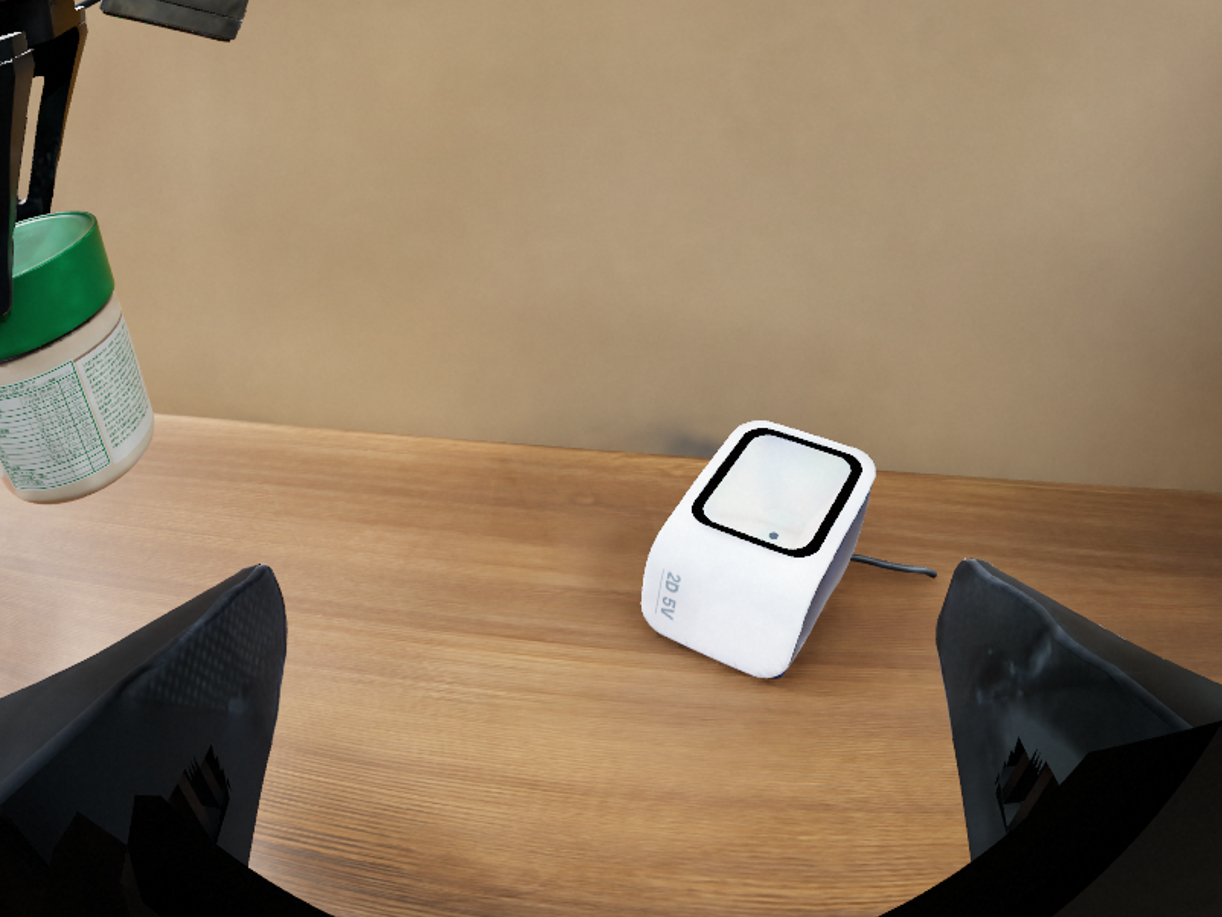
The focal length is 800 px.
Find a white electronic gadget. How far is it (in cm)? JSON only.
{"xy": [761, 581], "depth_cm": 37.5}
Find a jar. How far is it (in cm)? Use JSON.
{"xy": [67, 431], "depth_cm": 22.2}
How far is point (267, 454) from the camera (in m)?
0.589
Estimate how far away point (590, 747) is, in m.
0.342
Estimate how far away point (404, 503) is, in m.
0.534
